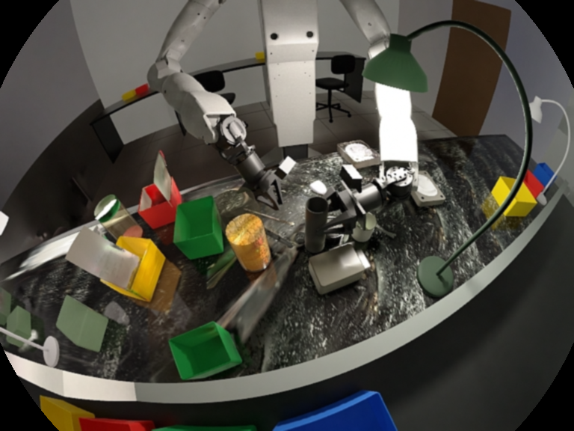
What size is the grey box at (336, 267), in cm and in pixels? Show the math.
Physical span ~ 11.1 cm
Endpoints: (312, 277), (359, 258)
Span in pixels = sqrt((359 - 312)**2 + (277 - 258)**2) = 51 px
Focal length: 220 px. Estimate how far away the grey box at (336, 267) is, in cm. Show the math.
Depth = focal length * physical span / span in pixels = 220 * 11.1 / 51 = 47.9 cm
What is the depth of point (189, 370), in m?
0.309
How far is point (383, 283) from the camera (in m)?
0.452
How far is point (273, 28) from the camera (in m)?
0.516
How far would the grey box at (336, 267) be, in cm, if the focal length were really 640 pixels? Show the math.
Depth = focal length * physical span / span in pixels = 640 * 11.1 / 51 = 139.3 cm
